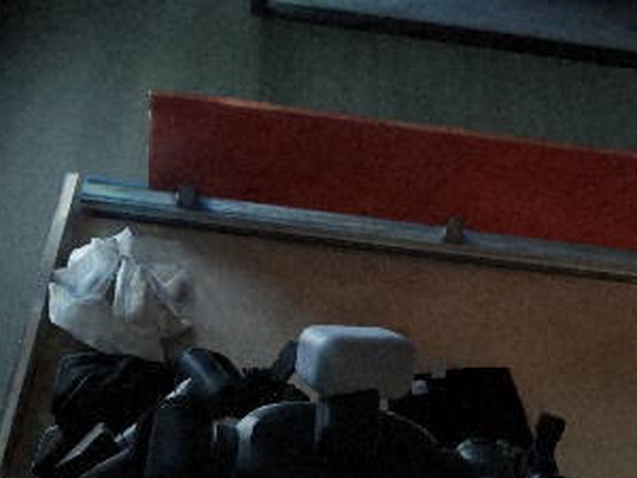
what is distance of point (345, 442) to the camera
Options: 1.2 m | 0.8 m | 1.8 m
1.2 m
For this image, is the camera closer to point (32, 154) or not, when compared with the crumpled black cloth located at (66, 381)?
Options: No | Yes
No
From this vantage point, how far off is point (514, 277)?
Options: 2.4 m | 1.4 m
2.4 m
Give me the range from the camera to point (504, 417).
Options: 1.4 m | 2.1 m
2.1 m
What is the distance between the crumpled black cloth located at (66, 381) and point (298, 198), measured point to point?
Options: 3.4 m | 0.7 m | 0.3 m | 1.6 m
0.7 m
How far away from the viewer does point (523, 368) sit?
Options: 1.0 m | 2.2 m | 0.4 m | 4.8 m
2.2 m
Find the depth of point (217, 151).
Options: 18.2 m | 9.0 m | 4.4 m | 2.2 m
2.2 m
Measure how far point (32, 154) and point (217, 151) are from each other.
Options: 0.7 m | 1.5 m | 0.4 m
1.5 m
